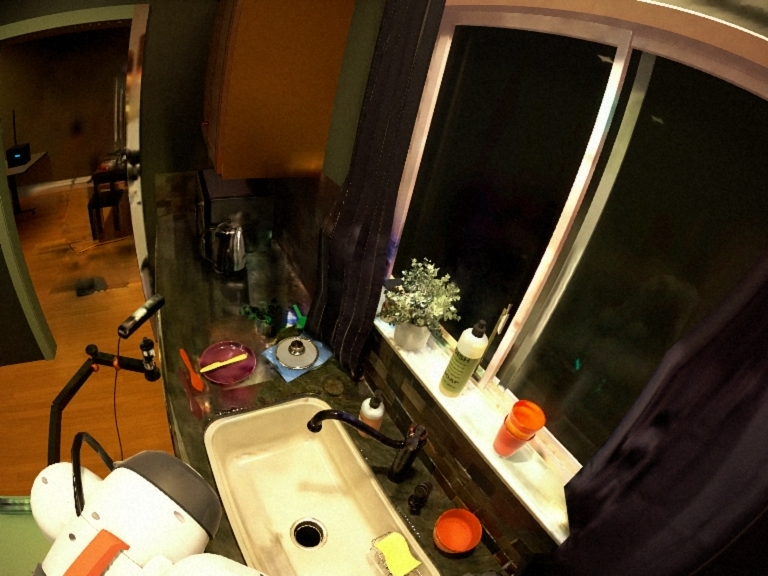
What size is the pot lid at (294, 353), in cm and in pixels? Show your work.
True span ≈ 15.1 cm
Opposite edges: (275, 353), (319, 353)
Apparent span = 319 − 275 = 44 px
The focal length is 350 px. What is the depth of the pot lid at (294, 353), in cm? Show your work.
Depth = focal length × true span / apparent span = 350 × 15.1 / 44 = 120.1 cm
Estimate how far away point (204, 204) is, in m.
1.363
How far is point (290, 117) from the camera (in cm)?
104.4
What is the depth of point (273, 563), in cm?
74.3
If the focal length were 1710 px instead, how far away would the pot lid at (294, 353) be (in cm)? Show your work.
Depth = focal length × true span / apparent span = 1710 × 15.1 / 44 = 586.8 cm
